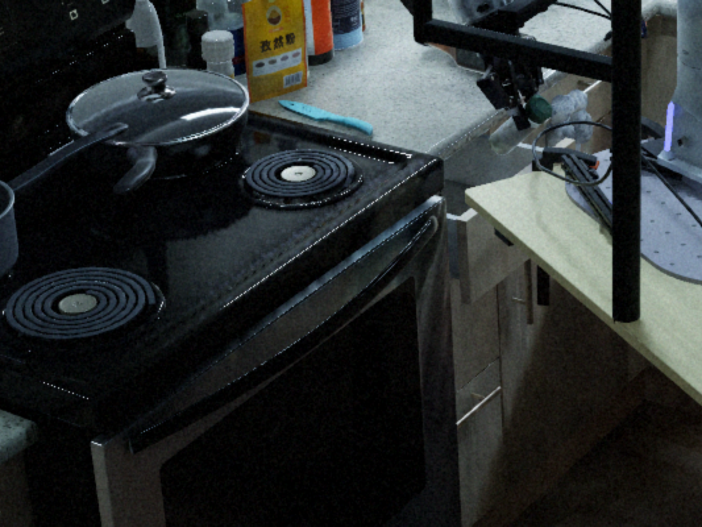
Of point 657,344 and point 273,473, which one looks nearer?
point 657,344

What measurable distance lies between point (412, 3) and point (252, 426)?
1.996 ft

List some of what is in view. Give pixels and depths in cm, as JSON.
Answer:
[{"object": "flat rectangular packet", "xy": [282, 42], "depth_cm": 359.0}, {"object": "glass lid", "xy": [191, 103], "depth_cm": 327.0}, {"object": "burner coil", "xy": [82, 316], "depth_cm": 290.1}, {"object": "frying pan", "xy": [200, 154], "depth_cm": 322.4}]

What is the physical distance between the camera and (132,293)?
2.948 m

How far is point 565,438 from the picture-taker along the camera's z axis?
159.82 inches

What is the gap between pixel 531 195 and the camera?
3154mm

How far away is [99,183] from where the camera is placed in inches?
128.80

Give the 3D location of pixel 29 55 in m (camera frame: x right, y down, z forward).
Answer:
(-0.470, -0.303, 3.317)

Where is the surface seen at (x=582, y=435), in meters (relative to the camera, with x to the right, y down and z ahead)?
(0.425, 0.315, 4.165)

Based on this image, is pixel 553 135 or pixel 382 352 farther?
pixel 553 135

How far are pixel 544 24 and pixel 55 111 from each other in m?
0.888

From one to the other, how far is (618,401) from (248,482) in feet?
4.518

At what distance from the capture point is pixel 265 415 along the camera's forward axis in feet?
9.937

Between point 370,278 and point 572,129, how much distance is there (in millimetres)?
667

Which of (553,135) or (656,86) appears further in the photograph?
(656,86)

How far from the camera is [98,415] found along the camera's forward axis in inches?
107.72

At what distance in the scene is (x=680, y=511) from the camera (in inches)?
158.06

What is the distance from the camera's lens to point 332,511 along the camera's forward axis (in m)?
3.227
